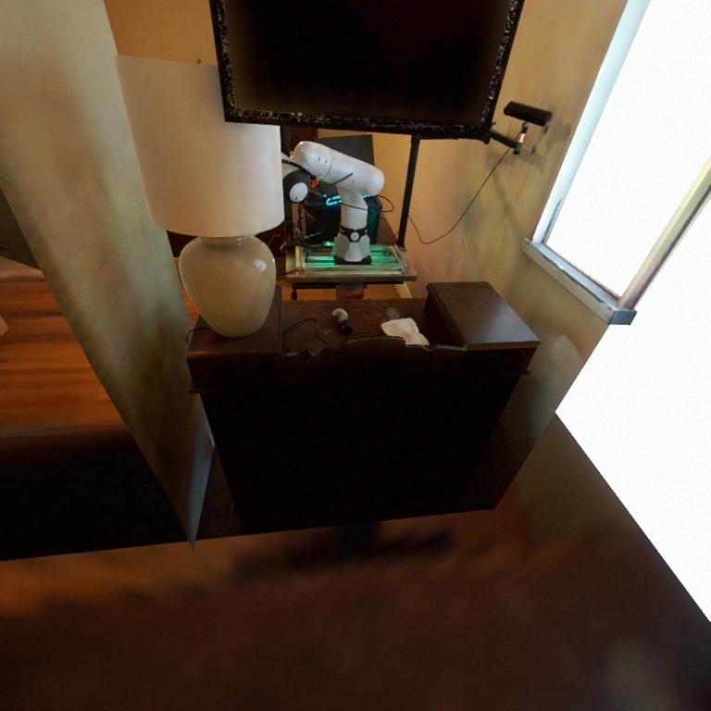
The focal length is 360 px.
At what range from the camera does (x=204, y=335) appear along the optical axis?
3.196 ft

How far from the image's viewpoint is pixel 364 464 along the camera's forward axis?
53.28 inches

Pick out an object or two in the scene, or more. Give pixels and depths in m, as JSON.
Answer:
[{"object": "cream lamp", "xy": [240, 184], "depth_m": 0.691}]

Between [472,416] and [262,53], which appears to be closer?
[262,53]

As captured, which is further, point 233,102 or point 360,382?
point 360,382

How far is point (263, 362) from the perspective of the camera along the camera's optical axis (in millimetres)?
962

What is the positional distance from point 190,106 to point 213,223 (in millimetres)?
192

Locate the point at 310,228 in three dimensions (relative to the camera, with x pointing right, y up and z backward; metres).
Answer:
(-0.225, 0.639, -1.791)

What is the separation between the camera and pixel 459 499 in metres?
1.65

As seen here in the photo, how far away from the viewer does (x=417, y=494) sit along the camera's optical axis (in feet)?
5.14

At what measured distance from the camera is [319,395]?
108.2cm

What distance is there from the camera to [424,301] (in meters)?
1.43

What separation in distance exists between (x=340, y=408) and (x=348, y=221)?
2.684 feet

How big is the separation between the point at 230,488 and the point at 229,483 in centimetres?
3.2

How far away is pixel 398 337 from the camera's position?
3.177 feet

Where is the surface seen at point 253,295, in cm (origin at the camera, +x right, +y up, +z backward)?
(-25.0, 14.6, -87.1)

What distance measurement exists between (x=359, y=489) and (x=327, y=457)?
0.907 feet

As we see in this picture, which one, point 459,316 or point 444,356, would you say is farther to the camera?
point 459,316
